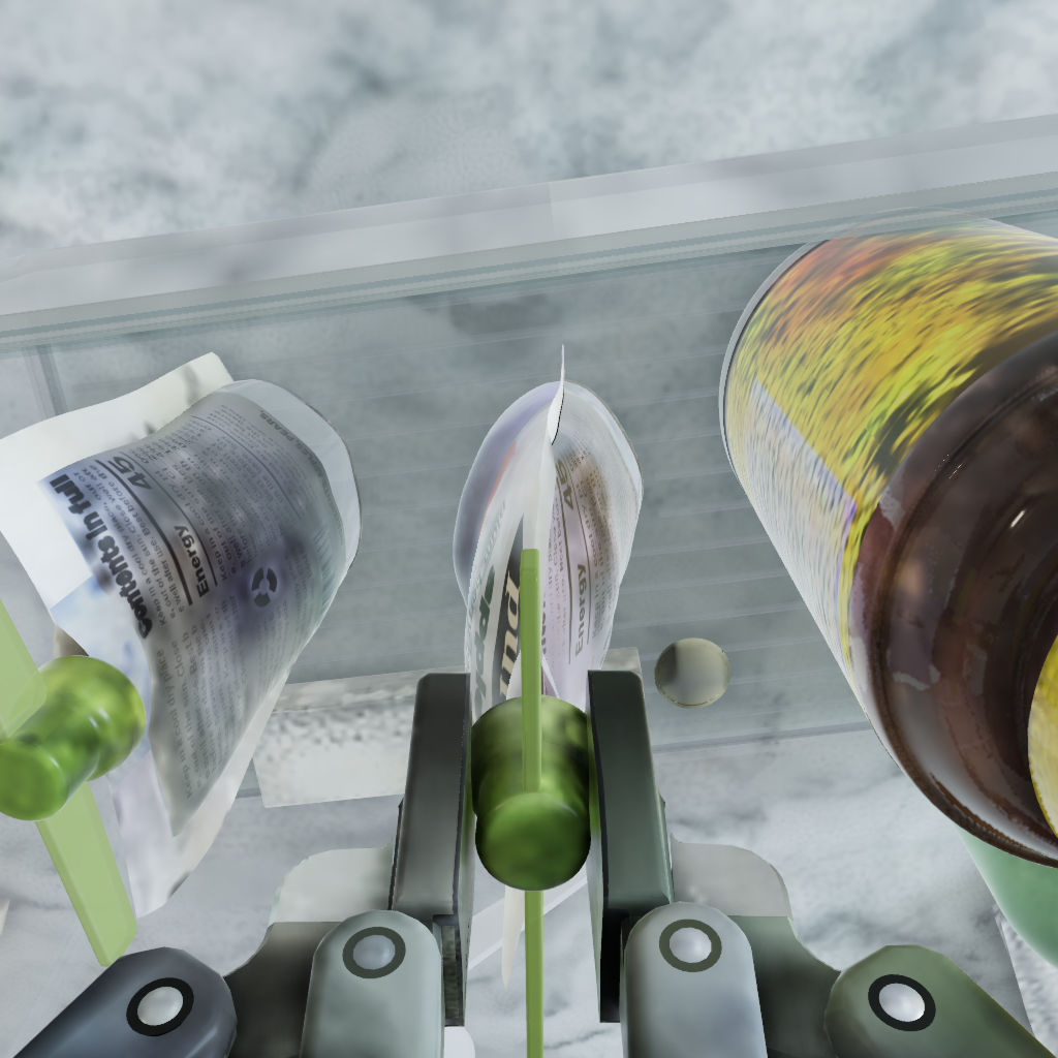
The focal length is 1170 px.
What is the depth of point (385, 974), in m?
0.11
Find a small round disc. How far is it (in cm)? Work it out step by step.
Pixel: (688, 667)
Edges: (654, 673), (730, 673)
Apparent size = 730 - 654 = 76 px
Actual size ≈ 1.9 cm
Depth = focal length · actual size / apparent size = 1170 · 1.9 / 76 = 29.2 cm
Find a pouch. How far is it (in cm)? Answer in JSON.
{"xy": [180, 573], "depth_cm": 19.6}
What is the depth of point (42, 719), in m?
0.16
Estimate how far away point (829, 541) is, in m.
0.17
